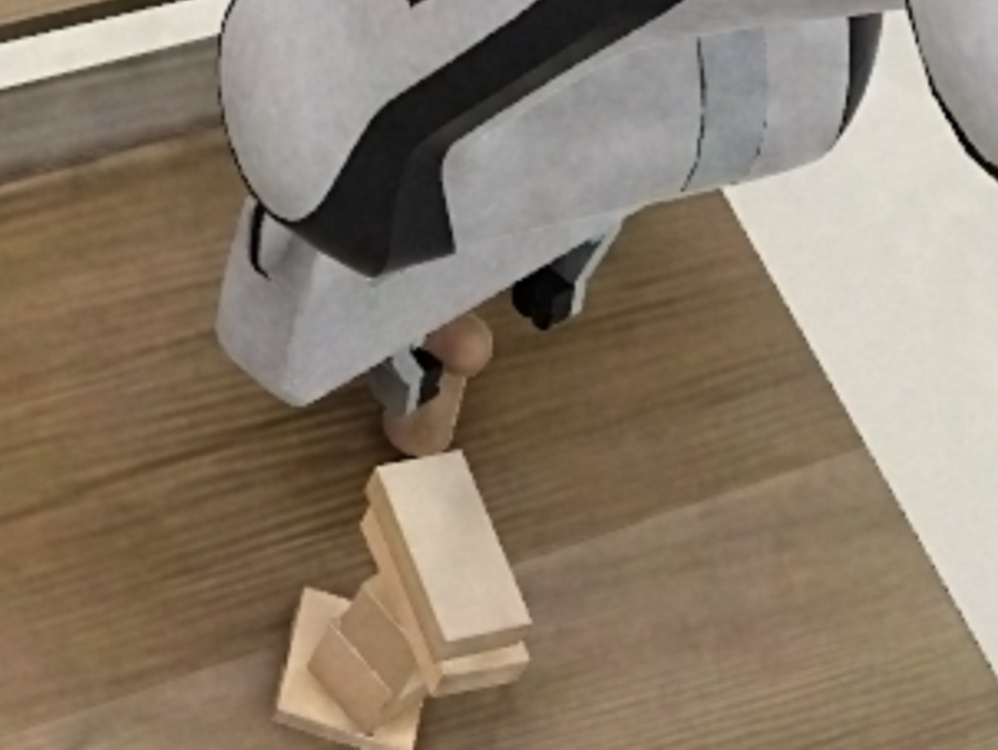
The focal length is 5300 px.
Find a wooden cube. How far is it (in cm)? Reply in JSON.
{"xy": [371, 616], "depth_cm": 160.5}
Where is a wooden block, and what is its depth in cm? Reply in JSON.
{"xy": [451, 553], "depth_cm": 158.0}
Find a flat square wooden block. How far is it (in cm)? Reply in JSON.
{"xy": [302, 698], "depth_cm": 164.3}
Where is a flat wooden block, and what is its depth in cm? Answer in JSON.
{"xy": [470, 669], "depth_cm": 157.8}
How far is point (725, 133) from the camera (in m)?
1.428
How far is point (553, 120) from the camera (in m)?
1.403
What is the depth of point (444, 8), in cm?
133.2
